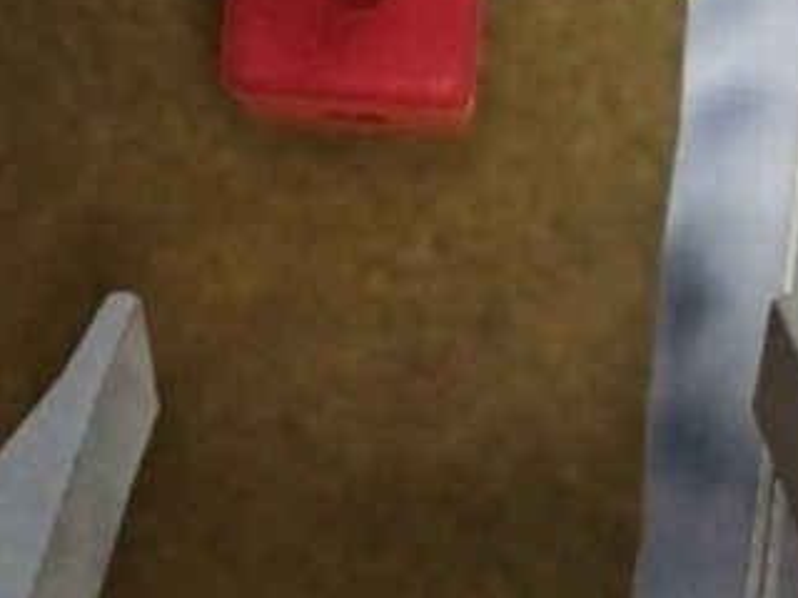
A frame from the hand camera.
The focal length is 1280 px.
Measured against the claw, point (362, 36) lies left.
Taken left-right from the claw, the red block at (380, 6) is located 10 mm to the left.
